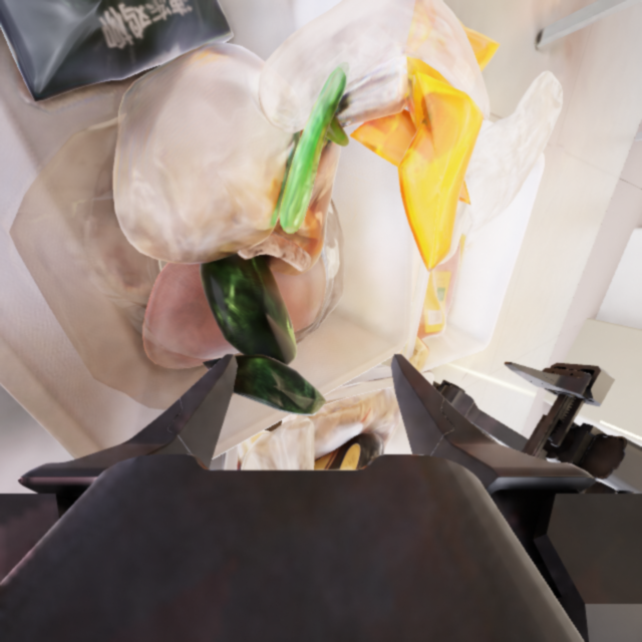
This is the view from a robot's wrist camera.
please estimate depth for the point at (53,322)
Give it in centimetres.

19.5 centimetres.

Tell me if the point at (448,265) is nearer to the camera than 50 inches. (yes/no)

Yes.

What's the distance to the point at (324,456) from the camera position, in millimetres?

408 millimetres.

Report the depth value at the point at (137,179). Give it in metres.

0.186 metres.

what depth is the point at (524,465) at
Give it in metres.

0.070 metres.

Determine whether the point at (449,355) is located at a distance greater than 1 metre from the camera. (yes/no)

No.

